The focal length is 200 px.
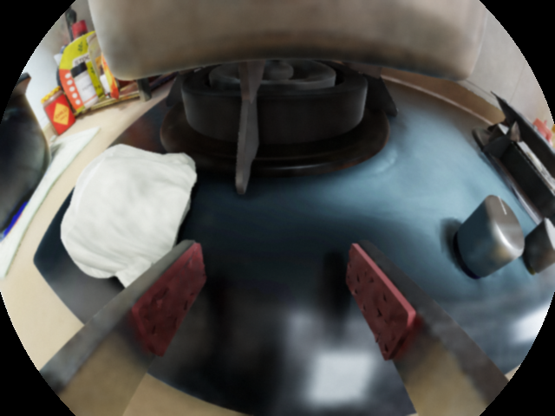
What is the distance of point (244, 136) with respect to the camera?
0.096 meters

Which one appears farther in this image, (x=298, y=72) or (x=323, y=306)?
(x=298, y=72)

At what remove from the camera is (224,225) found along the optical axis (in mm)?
96

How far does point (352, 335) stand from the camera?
64 mm

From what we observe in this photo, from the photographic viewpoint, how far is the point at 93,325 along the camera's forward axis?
2.2 cm

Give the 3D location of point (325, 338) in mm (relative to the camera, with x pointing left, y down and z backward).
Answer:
(-19, 50, -64)

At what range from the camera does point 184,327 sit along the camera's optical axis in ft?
0.216

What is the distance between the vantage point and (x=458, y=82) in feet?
0.891

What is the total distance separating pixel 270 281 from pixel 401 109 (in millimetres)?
247

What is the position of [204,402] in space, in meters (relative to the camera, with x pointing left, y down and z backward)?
(0.031, 0.082, -0.051)

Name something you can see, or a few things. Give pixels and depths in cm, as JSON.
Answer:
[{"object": "crumpled cloth", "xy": [149, 197], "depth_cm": 7.3}]

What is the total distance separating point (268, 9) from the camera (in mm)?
27

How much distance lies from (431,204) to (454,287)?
0.056m

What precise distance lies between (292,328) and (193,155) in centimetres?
11.7

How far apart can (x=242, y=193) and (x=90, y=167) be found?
0.279ft

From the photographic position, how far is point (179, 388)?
4.9cm

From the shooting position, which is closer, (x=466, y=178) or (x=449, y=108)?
(x=466, y=178)

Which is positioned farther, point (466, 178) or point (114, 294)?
point (466, 178)
